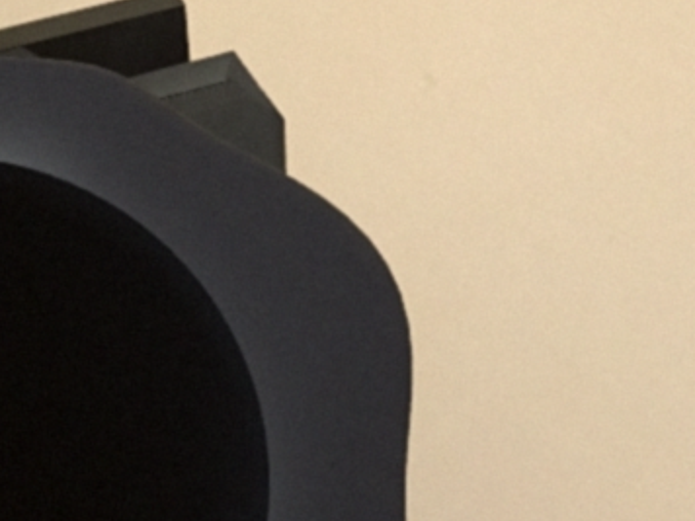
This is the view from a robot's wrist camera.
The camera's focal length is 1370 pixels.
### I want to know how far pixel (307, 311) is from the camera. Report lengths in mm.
72 mm

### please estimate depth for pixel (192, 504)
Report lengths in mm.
90 mm

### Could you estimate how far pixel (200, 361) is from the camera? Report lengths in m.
0.074 m

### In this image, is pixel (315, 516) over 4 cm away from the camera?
Yes

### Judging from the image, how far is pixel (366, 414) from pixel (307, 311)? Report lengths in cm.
0.6 cm

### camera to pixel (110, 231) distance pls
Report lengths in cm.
7.2 cm

